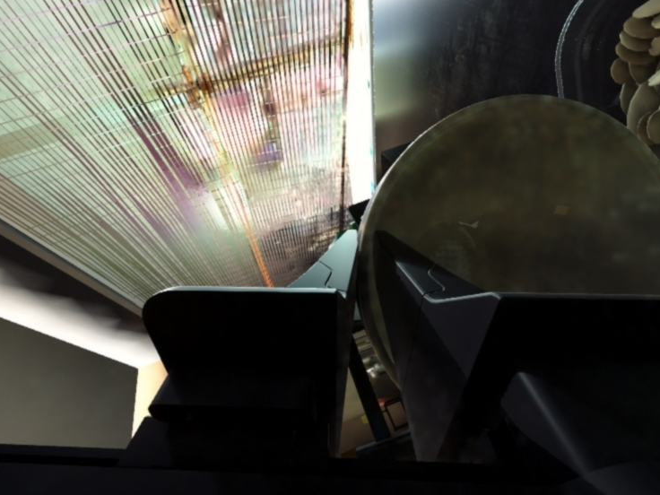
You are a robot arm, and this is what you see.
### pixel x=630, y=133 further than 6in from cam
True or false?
False.

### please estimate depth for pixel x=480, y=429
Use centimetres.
About 5cm.

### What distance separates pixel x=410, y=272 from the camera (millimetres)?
I'd say 72mm.

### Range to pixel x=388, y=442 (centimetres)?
79cm or so.

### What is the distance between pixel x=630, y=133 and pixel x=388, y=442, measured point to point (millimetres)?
Best guess: 915mm.

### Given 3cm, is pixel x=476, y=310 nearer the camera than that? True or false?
False.

